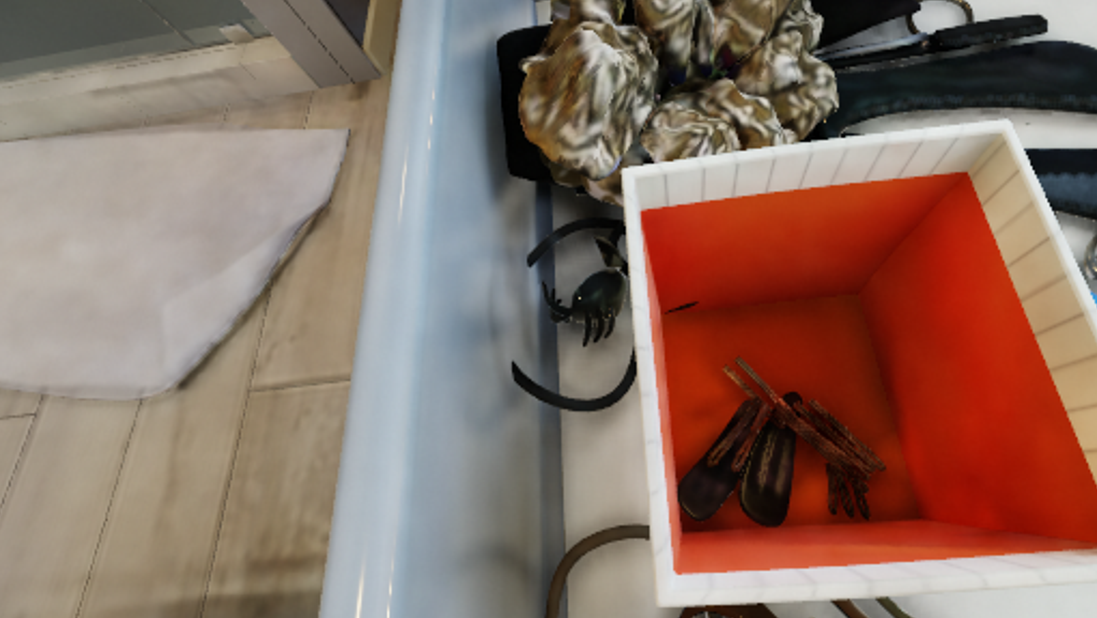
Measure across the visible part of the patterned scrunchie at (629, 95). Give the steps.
Real size ≈ 10.2 cm
Edge pixels: (518, 105), (808, 1)
Size in pixels = √((808 − 518)² + (105 − 1)²) = 308 px
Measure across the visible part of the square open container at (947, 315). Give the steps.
Real size ≈ 7.4 cm
Edge pixels: (900, 131), (937, 594)
Size in pixels = √((937 − 900)² + (594 − 131)²) = 464 px
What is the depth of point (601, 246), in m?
0.168
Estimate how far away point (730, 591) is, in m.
0.070
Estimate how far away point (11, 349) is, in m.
0.959
